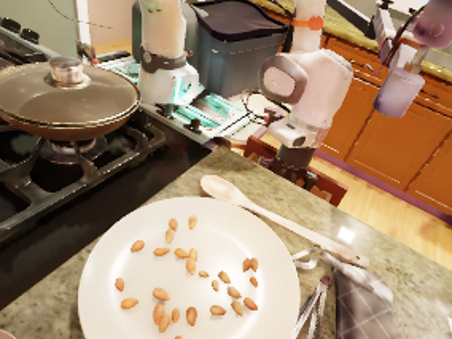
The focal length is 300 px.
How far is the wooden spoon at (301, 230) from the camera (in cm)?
47.8
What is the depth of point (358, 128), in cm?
204.4
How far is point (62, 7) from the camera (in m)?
1.31
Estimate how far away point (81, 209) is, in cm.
42.1
